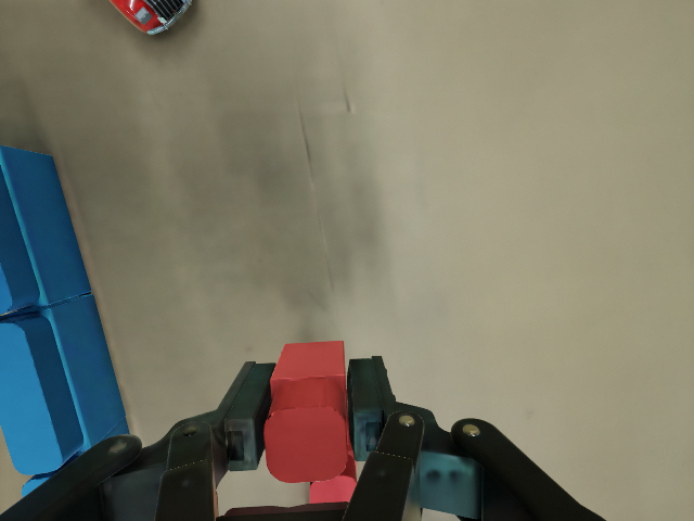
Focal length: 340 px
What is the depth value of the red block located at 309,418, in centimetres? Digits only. 11.8
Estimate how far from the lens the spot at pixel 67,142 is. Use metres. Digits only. 0.228
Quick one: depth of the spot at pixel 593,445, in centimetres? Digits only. 27.6
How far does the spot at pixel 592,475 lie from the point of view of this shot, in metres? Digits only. 0.280
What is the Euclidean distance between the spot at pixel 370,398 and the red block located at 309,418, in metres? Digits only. 0.024
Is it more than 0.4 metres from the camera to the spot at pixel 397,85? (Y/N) N
